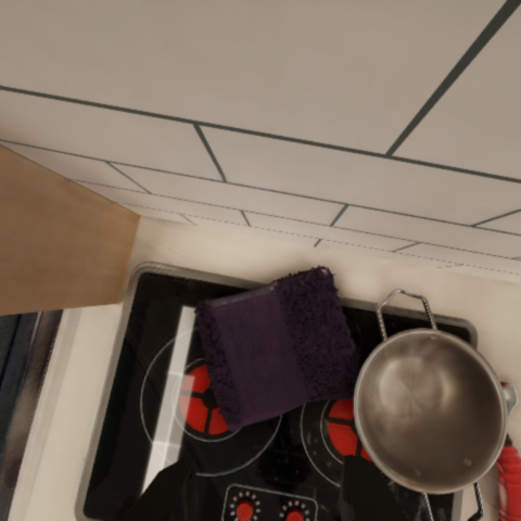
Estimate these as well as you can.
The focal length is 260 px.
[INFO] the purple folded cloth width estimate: 4 in
